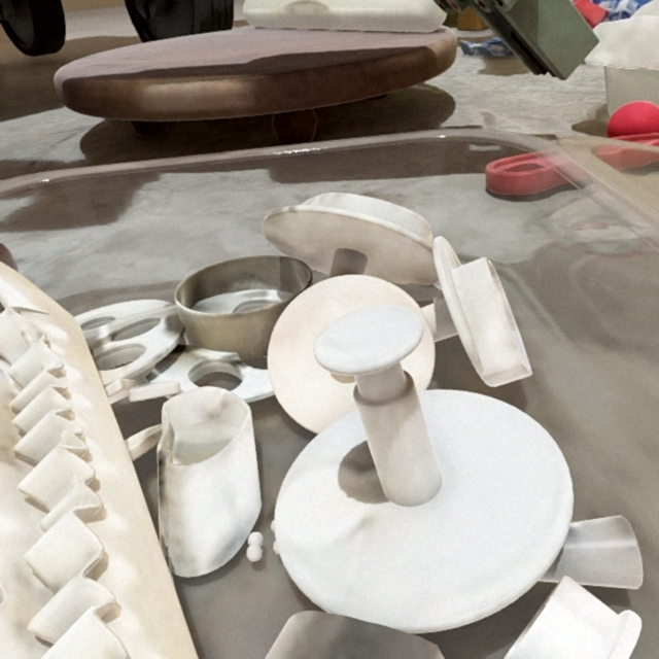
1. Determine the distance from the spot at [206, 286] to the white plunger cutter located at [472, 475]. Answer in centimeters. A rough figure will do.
11 centimetres
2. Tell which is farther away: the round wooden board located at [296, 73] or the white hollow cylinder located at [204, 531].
The round wooden board
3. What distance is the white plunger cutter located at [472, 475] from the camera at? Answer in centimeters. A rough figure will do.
10 centimetres
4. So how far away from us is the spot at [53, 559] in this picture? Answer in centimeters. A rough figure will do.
8 centimetres
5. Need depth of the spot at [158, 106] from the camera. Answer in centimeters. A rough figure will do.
29 centimetres
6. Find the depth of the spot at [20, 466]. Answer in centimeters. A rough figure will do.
10 centimetres
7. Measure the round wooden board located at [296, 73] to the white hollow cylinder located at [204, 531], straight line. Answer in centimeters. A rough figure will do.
25 centimetres
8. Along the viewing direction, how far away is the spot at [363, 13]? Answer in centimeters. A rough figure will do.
39 centimetres
